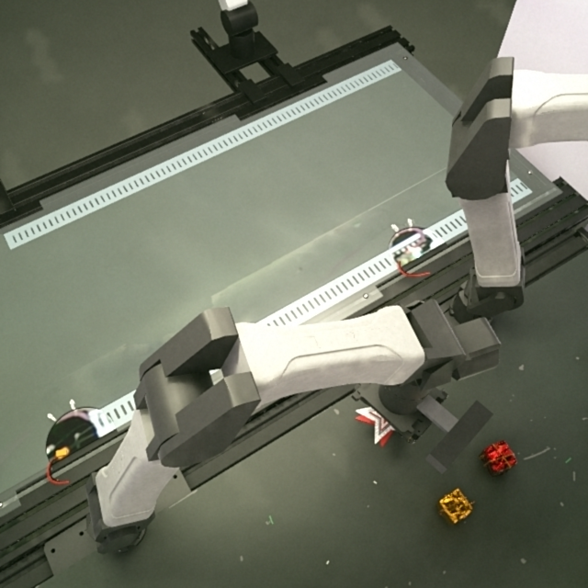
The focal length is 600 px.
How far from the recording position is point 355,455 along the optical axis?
85.8 centimetres

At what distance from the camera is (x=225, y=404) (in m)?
0.47

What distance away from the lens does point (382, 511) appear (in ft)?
2.69

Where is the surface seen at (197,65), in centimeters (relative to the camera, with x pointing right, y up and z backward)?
(-38.3, 91.1, -240.3)

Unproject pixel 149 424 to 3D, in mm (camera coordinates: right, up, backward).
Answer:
(-134, -121, -557)

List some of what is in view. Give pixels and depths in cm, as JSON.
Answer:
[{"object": "gold gift box ornament", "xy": [452, 513], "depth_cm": 78.4}, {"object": "red gift box ornament", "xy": [503, 458], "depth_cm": 81.6}]

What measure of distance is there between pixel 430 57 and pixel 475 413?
80.89 inches

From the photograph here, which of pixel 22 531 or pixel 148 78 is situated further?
pixel 148 78

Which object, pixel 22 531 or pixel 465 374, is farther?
pixel 22 531

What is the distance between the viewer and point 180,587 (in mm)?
774

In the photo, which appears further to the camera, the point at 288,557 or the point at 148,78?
the point at 148,78

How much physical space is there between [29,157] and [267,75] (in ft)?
3.10

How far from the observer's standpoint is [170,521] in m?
0.81

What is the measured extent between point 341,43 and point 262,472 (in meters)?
2.07

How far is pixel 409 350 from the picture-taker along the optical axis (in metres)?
0.56

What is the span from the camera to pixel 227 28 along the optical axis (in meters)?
1.21

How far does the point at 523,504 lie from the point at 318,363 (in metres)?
0.48

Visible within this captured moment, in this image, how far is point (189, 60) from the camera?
95.28 inches
